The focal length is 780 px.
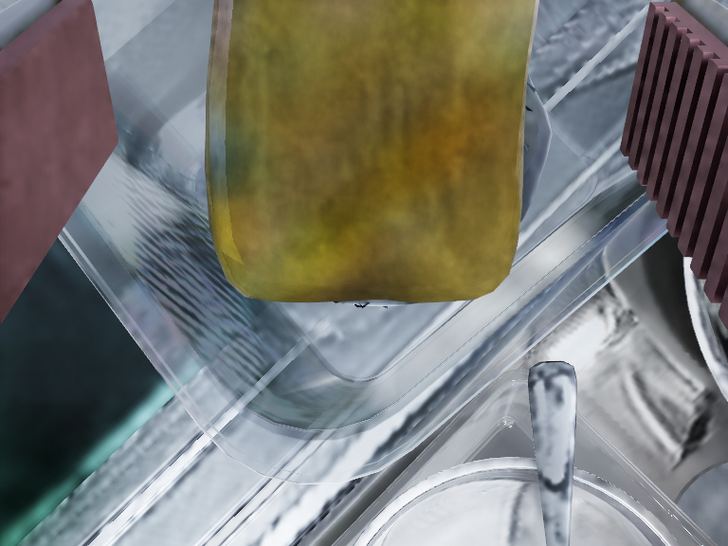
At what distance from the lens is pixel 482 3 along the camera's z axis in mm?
128

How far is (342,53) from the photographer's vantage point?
132mm

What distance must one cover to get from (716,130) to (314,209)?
0.258ft

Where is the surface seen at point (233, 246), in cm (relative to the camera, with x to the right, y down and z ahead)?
(-2.4, -0.5, 14.4)

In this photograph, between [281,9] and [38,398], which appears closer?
[281,9]

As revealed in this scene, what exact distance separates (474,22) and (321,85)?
28 mm

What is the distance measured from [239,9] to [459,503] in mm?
257

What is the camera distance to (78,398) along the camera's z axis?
190mm

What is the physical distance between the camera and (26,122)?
0.08 m

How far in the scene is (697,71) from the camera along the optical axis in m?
0.08

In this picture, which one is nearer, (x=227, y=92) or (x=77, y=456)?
(x=227, y=92)

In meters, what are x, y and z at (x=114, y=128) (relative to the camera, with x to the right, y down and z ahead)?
(-0.033, -0.019, 0.103)

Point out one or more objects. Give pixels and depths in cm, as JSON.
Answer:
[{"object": "spoon", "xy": [556, 386], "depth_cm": 28.7}]

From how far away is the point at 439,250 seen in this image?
14.3 centimetres

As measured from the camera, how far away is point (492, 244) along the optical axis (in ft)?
0.48

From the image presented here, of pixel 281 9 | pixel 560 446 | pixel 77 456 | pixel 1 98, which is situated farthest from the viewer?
pixel 560 446

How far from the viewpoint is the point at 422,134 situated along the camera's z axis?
135mm

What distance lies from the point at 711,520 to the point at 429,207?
10.90 inches
